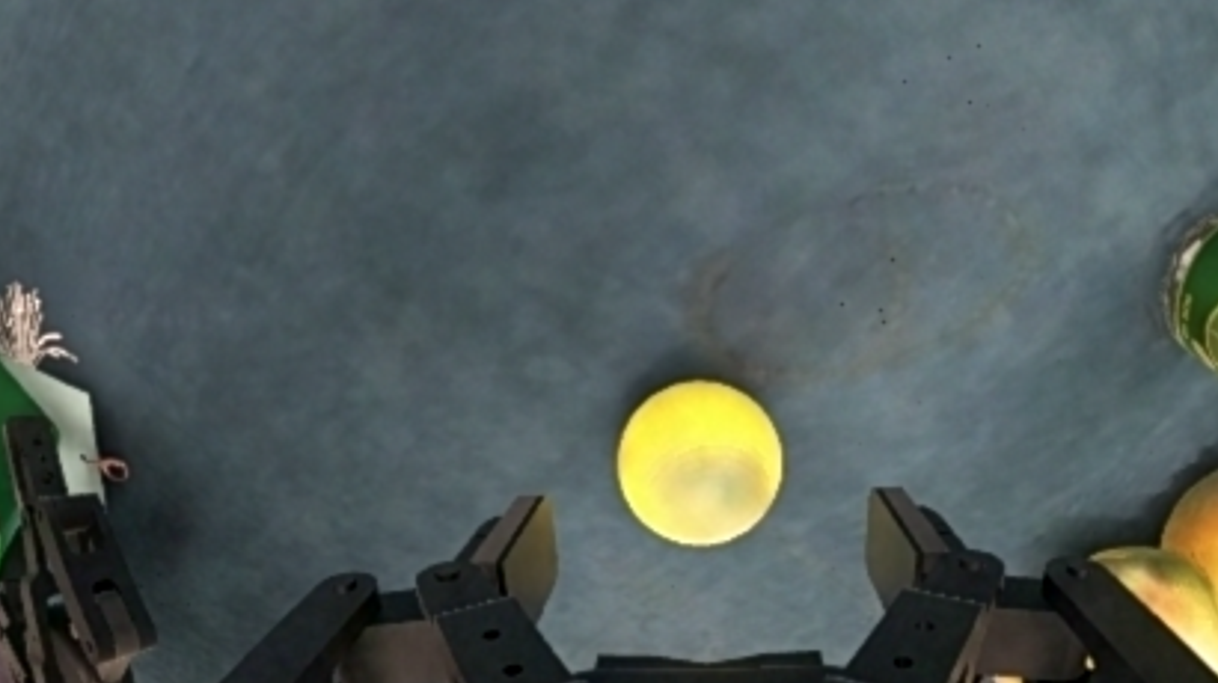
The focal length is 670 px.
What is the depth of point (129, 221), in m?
0.152
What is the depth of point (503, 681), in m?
0.071
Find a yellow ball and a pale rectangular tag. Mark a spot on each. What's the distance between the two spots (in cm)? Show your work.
Yellow ball: at (684, 467), depth ~ 18.1 cm
Pale rectangular tag: at (63, 405), depth ~ 17.1 cm
Offset in the image plane ~ 24.1 cm
Depth offset = 18.1 - 17.1 = 1.0 cm
Distance = sqrt(offset in the image plane**2 + depth offset**2) = sqrt(24.1**2 + 1.0**2) = 24.1 cm
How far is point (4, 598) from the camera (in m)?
0.157
